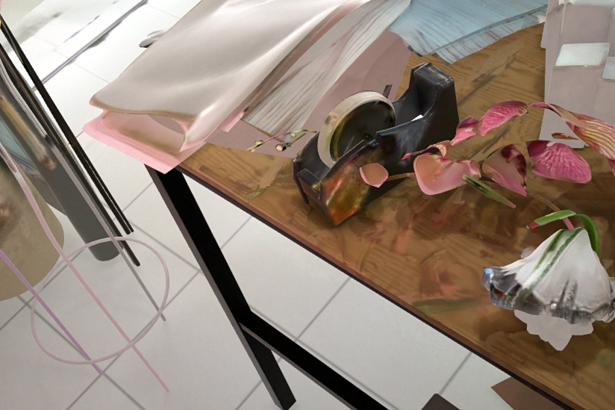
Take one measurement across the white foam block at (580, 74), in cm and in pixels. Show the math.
True span ≈ 4.3 cm
Edges: (553, 67), (598, 79)
Span in the image = √((598 - 553)² + (79 - 67)²) = 47 px
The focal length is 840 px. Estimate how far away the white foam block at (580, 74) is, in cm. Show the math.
Distance = focal length × true span / span in the image = 840 × 4.3 / 47 = 76.9 cm
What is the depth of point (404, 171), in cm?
86.3
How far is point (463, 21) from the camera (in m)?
0.952
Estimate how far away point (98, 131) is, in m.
1.047
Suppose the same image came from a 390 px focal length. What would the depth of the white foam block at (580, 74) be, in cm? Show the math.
Distance = focal length × true span / span in the image = 390 × 4.3 / 47 = 35.7 cm
